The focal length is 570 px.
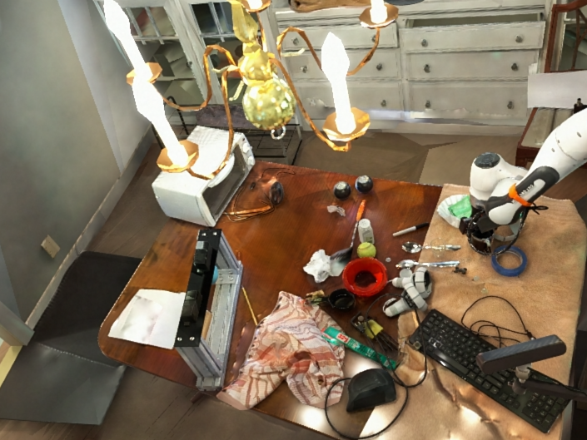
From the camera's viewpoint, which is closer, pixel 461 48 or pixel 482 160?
pixel 482 160

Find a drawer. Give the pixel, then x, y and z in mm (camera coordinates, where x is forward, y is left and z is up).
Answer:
(490, 101), at (3132, -1083, 653)

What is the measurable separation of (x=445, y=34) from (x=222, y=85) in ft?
6.771

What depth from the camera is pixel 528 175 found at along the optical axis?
1.460 metres

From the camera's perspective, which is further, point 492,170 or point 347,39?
point 347,39

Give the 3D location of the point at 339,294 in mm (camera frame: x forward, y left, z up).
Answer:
(1929, -155, -255)

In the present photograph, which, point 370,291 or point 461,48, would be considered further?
point 461,48

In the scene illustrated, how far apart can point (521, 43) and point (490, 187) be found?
56.82 inches

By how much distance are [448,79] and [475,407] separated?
6.538 ft

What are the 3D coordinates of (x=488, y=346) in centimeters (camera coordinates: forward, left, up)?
(168.2, -57.6, -37.4)

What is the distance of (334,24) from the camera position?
9.813ft

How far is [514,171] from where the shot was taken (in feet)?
5.255

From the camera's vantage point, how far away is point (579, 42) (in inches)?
102.96

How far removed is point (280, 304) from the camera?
1924mm

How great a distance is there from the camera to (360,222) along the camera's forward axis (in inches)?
77.70

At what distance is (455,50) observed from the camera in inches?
112.90

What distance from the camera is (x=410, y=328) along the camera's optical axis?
179.5 centimetres

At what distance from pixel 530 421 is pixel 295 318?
75.4 cm
